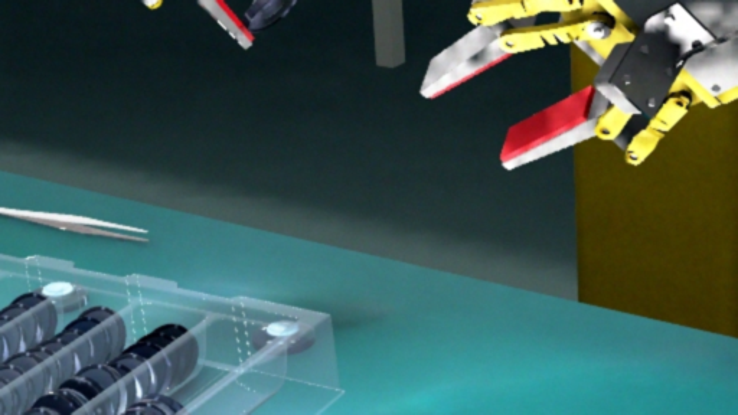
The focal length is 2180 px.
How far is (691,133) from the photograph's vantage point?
156.5cm

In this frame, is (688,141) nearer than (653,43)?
No

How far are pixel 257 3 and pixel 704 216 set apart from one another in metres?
0.52

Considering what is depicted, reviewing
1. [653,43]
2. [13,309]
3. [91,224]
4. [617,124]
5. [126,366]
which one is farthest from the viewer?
[91,224]

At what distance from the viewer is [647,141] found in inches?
39.83

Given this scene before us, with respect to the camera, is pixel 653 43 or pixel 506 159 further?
pixel 506 159

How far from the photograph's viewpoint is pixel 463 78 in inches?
40.13

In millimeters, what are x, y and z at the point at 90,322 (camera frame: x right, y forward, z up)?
(-154, 1202, -63)

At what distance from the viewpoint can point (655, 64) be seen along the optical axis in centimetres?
94.5

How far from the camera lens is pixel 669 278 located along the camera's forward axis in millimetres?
1619

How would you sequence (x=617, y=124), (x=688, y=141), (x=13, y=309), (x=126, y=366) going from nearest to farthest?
(x=617, y=124), (x=126, y=366), (x=13, y=309), (x=688, y=141)

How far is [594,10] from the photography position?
96.3cm

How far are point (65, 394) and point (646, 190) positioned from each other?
0.62m

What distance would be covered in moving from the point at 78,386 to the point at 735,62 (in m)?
0.38

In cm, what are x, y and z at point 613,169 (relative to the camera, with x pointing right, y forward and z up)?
(18.1, 161.7, 2.8)

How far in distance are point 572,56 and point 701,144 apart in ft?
0.39

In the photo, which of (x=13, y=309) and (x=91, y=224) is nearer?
(x=13, y=309)

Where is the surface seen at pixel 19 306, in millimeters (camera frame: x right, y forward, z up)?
(-197, 1226, -56)

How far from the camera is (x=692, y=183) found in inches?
62.16

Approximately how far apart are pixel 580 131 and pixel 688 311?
622mm

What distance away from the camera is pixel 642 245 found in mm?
1624

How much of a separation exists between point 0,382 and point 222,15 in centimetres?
23.0

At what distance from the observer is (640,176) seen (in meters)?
1.60
